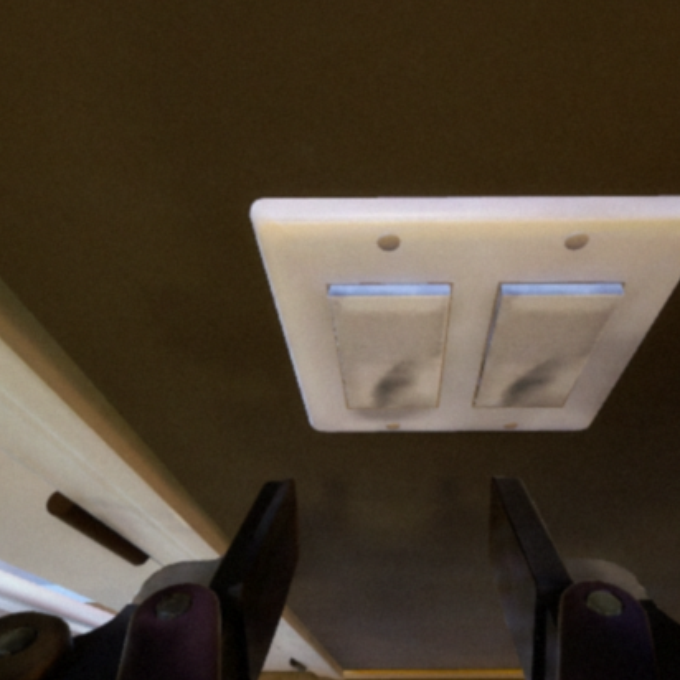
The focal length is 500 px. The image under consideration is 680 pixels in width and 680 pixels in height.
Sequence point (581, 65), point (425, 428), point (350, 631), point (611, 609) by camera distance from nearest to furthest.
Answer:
point (611, 609)
point (581, 65)
point (425, 428)
point (350, 631)

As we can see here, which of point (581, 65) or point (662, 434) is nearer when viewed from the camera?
point (581, 65)

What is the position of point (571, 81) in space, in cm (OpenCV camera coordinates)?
(4.6, -5.1, 9.5)

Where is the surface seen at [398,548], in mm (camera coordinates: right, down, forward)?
(44, 146, 351)

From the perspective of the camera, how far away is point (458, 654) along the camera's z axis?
0.817 metres

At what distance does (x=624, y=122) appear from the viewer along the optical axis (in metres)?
0.100

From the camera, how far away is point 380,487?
0.868ft

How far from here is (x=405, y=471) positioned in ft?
0.808

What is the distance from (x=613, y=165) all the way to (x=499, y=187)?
26 mm

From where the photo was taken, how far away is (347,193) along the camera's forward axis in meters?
0.121

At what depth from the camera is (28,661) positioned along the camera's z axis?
0.068 meters

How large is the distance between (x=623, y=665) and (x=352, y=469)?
194 mm

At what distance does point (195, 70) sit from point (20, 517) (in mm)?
321

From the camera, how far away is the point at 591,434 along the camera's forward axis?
0.678 ft

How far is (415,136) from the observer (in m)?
0.107

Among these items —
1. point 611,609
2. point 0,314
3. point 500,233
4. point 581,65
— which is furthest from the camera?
point 0,314

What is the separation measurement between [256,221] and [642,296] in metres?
0.105

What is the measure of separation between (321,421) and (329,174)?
107 mm

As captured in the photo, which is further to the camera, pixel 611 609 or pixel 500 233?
pixel 500 233

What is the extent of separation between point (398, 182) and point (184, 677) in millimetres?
100

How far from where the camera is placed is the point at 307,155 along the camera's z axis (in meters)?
0.114

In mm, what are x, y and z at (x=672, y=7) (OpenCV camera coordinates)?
(59, -59, 83)

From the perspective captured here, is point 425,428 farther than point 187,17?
Yes
